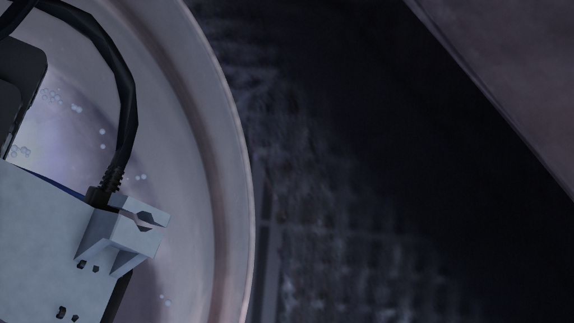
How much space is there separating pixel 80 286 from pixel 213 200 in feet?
0.321

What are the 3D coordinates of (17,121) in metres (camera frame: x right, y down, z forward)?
(-0.103, -0.015, 0.706)

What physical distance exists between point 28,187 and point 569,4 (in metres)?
0.222

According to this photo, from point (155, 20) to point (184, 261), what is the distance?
0.141 metres

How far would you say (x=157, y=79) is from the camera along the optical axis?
0.792 metres

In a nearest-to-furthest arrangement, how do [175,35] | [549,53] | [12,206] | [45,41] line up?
[549,53]
[12,206]
[175,35]
[45,41]

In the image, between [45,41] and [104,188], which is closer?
[104,188]

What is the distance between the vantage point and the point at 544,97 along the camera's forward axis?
653mm

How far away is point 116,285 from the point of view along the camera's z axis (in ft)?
2.305

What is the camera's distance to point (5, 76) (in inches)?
27.85

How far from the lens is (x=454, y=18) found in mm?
681

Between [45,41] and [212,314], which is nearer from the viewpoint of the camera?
[212,314]

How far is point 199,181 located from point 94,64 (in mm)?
106

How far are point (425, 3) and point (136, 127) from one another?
4.79 inches

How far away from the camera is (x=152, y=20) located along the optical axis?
0.762 meters

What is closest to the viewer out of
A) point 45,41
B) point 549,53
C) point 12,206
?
point 549,53

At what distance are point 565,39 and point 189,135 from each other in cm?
23.2

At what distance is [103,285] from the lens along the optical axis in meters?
0.692

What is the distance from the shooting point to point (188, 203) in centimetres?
82.3

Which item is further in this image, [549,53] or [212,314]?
[212,314]

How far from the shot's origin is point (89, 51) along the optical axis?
2.789 feet

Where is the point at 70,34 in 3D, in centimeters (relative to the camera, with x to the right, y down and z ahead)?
(-10.0, -5.8, 84.9)

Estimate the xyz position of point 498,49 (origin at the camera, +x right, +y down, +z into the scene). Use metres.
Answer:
(0.076, -0.040, 0.660)
